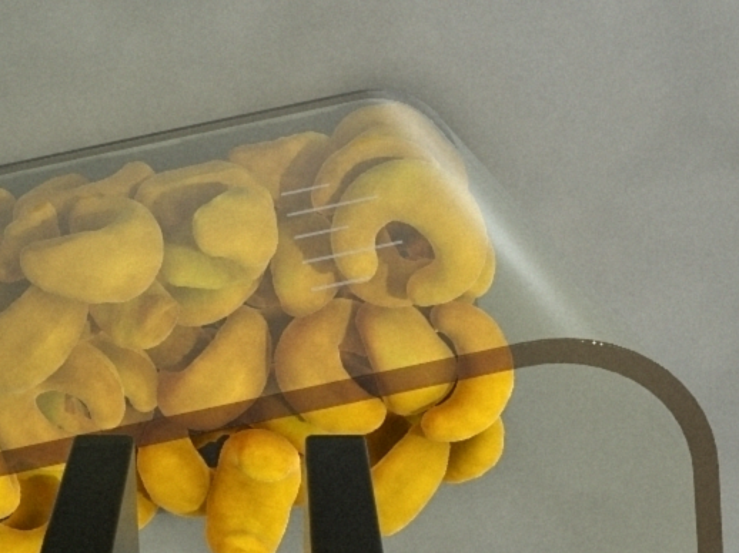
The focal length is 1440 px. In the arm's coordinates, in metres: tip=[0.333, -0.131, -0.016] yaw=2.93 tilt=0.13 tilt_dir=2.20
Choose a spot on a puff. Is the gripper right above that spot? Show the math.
Puff: at (250, 488)
Where the gripper would land: (217, 427)
Error right in the image ≈ 0.013 m
Error up in the image ≈ -0.076 m
Image right, in the arm's axes = (cos(yaw), sin(yaw)) = (cos(2.93), sin(2.93)) = (-0.978, 0.210)
Image up, in the arm's axes = (-sin(yaw), cos(yaw)) = (-0.210, -0.978)
Move = error right × image right + error up × image up = 0.013 × (-0.978, 0.210) + (-0.076) × (-0.210, -0.978) = (0.003, 0.077) m
Target = tip + move = (0.333, -0.131) + (0.003, 0.077) = (0.336, -0.054) m
Length of the move = √(0.003² + 0.077²) = 0.077 m
Lined up (within 0.02 m)? 0.077 ≥ 0.02, so no
